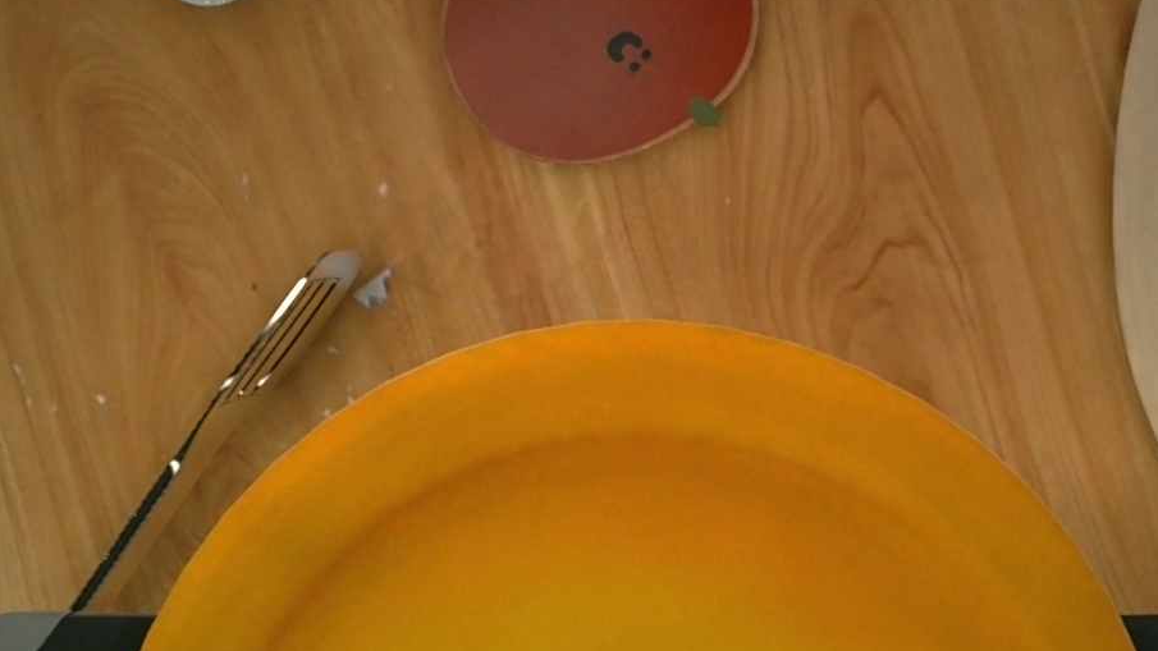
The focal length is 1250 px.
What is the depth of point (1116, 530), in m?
0.344
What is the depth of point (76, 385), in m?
0.363
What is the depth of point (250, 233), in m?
0.357
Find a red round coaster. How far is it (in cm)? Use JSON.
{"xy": [630, 15], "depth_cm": 34.3}
